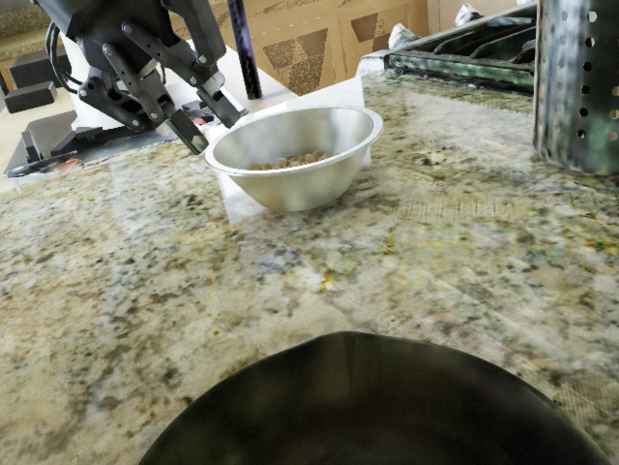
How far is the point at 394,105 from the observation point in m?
0.586

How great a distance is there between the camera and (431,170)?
42.8 cm

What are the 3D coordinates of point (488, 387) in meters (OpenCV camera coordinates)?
(0.067, 0.058, 0.202)

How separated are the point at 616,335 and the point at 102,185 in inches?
18.01

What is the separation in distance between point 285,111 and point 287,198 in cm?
11.7

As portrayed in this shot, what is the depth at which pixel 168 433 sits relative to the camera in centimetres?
19.8

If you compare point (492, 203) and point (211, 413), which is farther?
point (492, 203)

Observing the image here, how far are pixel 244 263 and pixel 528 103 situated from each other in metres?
0.337

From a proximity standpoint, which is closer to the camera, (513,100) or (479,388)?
(479,388)

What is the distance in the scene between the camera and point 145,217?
1.459ft

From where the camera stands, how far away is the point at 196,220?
1.388ft

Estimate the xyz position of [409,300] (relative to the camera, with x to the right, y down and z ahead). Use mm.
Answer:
(55, 37, 293)

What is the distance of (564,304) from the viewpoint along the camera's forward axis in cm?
27.1

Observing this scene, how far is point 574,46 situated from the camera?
1.133 ft

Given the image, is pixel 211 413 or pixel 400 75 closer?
pixel 211 413

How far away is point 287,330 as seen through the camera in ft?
0.944

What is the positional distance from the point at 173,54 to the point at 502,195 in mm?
256
